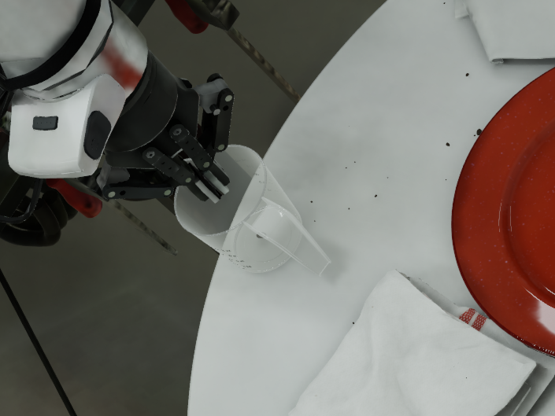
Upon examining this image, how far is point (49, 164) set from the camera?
37.07 inches

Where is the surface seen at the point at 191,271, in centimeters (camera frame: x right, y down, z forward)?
(-13.2, 9.8, 217.6)

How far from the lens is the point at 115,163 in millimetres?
1046

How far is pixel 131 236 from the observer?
2.267m

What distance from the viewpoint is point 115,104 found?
95.4 centimetres

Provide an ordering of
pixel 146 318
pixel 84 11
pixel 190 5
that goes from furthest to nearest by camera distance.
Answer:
pixel 146 318, pixel 190 5, pixel 84 11

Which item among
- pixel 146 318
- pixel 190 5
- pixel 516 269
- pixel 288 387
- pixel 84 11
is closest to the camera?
pixel 84 11

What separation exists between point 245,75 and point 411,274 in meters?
1.261

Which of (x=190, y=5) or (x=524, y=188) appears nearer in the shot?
(x=524, y=188)

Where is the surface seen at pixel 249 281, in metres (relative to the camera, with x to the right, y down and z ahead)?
(-0.023, 0.061, 1.172)

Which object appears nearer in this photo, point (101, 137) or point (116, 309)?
point (101, 137)

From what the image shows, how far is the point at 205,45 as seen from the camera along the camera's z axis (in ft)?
7.880

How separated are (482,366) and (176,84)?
0.976 ft

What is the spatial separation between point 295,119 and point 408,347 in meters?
0.273

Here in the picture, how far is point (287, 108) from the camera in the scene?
7.379 feet

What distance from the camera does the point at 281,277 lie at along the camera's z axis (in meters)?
1.159

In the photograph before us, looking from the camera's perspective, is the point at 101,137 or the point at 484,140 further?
the point at 484,140

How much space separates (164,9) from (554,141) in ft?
4.906

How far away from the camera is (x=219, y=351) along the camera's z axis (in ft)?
3.779

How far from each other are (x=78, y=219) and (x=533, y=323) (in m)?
1.429

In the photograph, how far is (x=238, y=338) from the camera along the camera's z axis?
3.770 ft

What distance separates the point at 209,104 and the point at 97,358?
1.185 metres

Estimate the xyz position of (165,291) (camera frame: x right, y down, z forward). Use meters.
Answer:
(-0.172, 0.128, 2.180)
